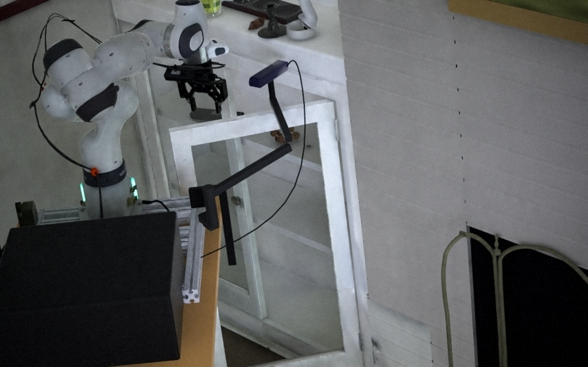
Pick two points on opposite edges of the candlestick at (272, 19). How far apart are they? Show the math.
Real size ~ 11.0 cm
Endpoints: (272, 2), (272, 38)
Apparent size = 38 - 2 = 36 px
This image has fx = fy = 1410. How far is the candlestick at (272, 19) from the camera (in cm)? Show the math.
Distance = focal length * real size / apparent size = 1410 * 11.0 / 36 = 430.8 cm
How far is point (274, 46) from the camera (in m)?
4.203
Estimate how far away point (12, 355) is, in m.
3.337
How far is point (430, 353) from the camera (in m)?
4.268
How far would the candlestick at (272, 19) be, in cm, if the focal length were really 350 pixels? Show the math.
Distance = focal length * real size / apparent size = 350 * 11.0 / 36 = 106.9 cm
